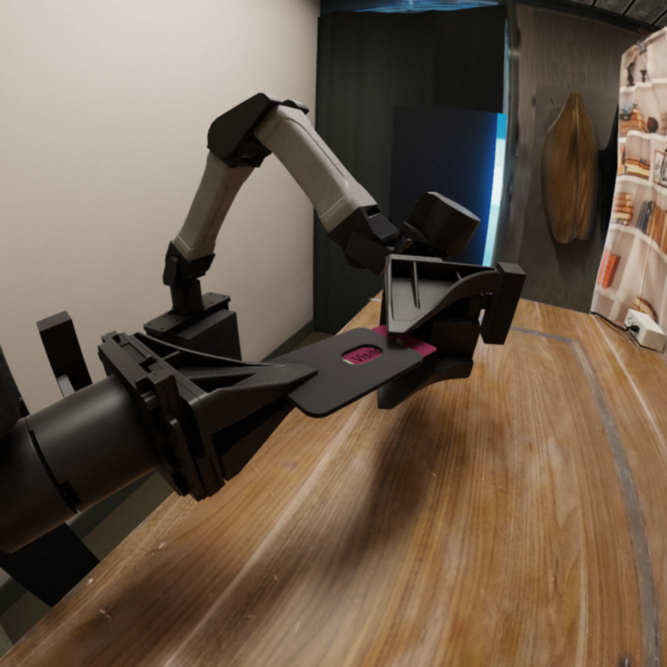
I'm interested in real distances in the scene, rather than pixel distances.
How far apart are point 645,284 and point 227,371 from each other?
1.020 metres

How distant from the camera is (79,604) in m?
0.158

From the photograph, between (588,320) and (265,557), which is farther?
(588,320)

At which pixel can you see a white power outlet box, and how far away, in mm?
(634,324), 612 mm

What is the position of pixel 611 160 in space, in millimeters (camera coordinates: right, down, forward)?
(1479, -921, 1226)

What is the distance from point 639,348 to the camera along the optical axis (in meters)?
0.561

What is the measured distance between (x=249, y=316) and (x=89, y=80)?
1.365 metres

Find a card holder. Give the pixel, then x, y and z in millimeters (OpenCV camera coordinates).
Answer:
(325, 400), at (-4, 36, 182)

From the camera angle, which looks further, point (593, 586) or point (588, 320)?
point (588, 320)

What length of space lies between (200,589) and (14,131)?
109.6 cm

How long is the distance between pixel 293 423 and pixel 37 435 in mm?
302

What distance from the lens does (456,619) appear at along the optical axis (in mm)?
181

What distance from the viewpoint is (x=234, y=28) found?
1065 mm

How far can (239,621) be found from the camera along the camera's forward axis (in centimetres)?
18.1

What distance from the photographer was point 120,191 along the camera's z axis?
91.5cm

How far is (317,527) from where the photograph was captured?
0.266 metres

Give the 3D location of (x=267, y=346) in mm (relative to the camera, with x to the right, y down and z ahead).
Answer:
(-398, 80, 2032)

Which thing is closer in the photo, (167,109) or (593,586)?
(593,586)

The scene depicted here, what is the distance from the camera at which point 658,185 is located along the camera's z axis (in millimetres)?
533
